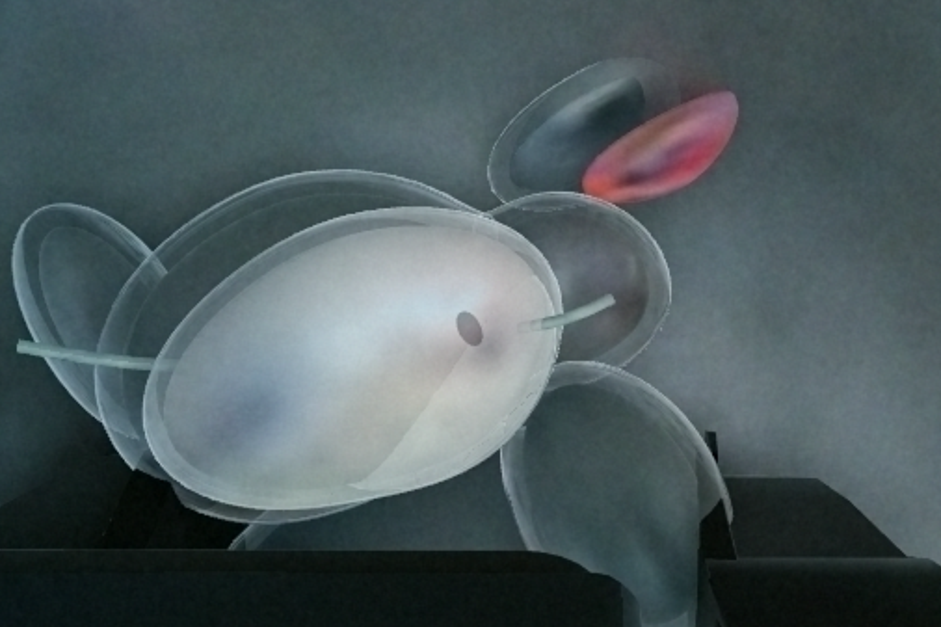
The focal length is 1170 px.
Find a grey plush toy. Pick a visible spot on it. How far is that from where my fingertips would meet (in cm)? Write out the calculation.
Where the fingertips would meet: at (459, 528), depth ≈ 10.9 cm
Grey plush toy: at (363, 330), depth ≈ 7.7 cm
Forward = object depth - fingertip depth = 7.7 - 10.9 = -3.2 cm
Right of the fingertips ≈ -0.3 cm
Down from the fingertips ≈ -1.9 cm
Distance = √(forward² + right² + down²) = √((-3.2)² + (-0.3)² + (-1.9)²) = 3.7 cm
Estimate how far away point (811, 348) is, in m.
0.110
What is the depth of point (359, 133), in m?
0.100
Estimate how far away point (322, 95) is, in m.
0.096
